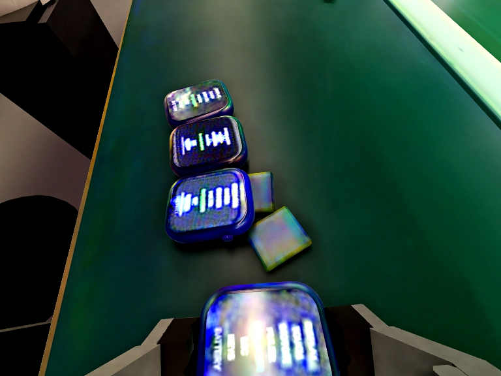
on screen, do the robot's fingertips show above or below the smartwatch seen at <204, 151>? below
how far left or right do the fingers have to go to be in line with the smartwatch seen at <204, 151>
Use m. left 0.034
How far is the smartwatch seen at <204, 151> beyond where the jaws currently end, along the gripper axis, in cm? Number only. 3.8
